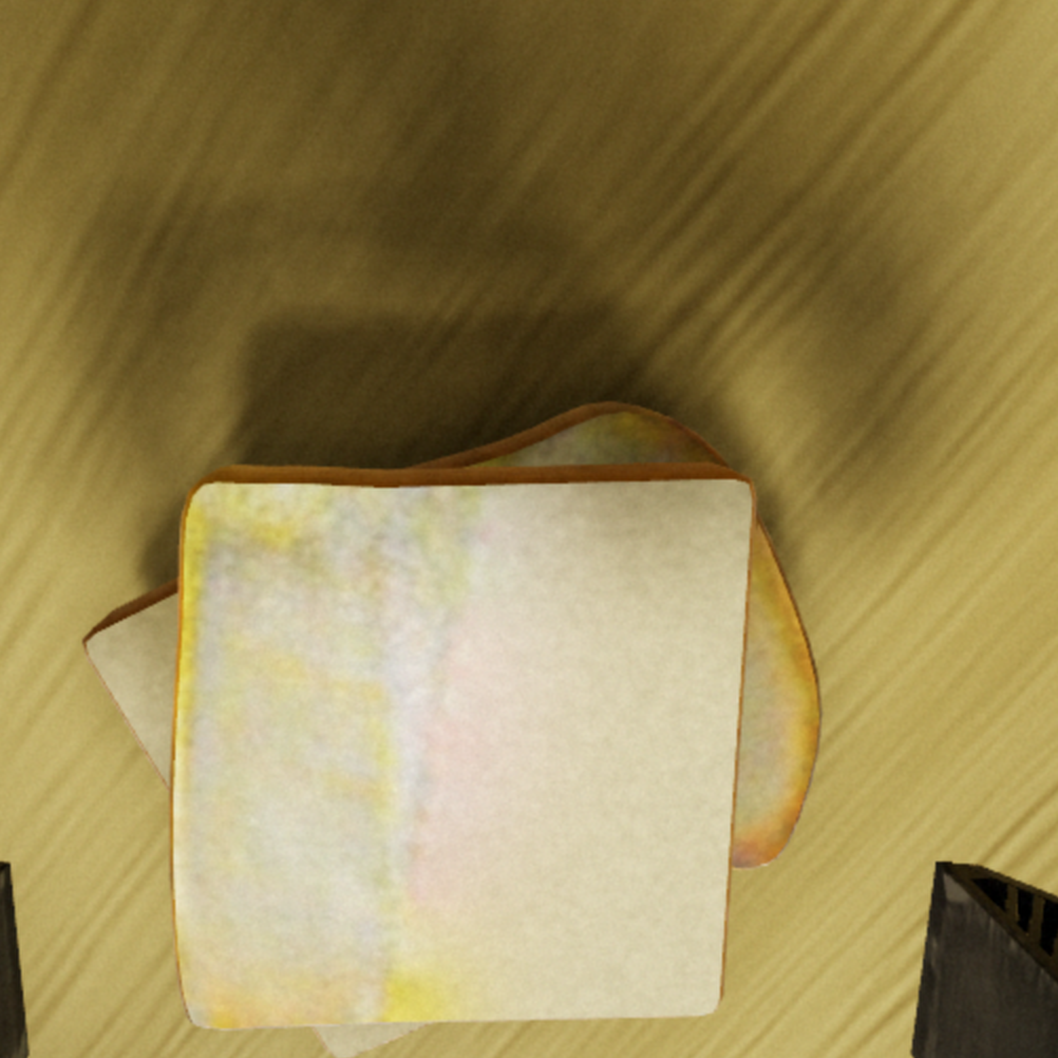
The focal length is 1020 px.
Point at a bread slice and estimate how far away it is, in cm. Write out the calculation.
Position in the image: (395, 752)
Opposite edges: (171, 747), (741, 744)
Size in the image = √((741 − 171)² + (747 − 744)²) = 570 px
Actual size ≈ 9.1 cm
Distance = focal length × actual size ÷ size in the image = 1020 × 9.1 ÷ 570 = 16.3 cm
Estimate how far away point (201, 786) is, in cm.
16.4
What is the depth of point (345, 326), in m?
0.188
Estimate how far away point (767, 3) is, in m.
0.174
